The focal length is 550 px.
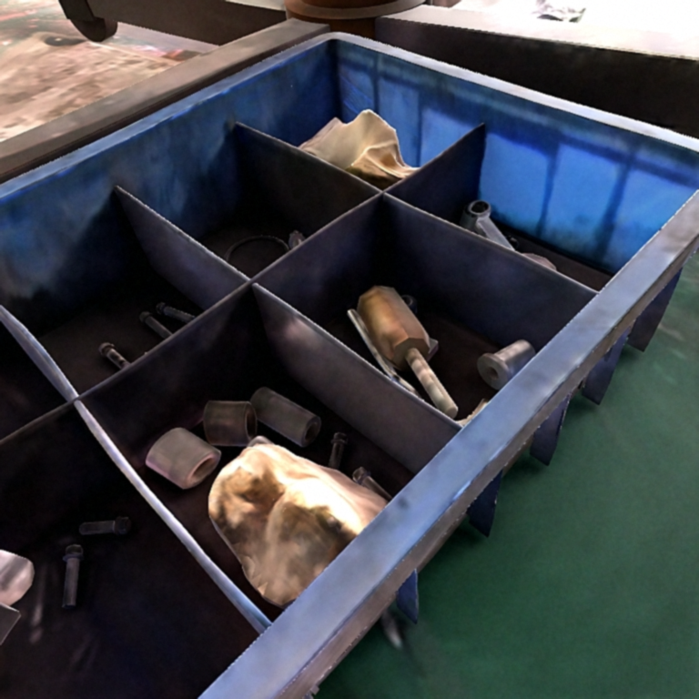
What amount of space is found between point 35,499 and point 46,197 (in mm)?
184

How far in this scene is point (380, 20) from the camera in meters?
0.483

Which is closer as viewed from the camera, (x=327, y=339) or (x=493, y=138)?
(x=327, y=339)

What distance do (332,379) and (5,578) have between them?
0.161m

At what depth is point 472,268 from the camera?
315 millimetres

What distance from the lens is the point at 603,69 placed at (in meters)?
0.411

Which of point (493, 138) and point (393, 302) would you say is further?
point (493, 138)

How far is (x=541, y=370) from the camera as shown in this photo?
8.11 inches

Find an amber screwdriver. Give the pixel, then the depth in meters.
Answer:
(390,321), 0.309 meters

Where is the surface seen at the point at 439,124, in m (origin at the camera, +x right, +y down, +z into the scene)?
(0.066, -0.165, 0.403)

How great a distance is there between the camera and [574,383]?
0.220 m

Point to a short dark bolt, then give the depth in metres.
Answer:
(118, 524), 0.270 metres

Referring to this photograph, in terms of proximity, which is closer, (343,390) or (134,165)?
(343,390)

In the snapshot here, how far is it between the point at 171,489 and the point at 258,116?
0.283 metres

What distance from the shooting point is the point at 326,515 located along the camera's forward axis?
20.8 centimetres

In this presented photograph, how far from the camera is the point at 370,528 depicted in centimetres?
17.0

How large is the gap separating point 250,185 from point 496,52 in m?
0.227

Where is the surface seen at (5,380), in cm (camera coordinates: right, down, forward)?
(-21.9, 2.0, 35.0)

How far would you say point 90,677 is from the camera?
0.232 m

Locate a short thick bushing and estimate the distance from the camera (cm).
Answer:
(175, 450), 28.4 cm

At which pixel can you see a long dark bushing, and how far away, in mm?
(294, 418), 292 mm
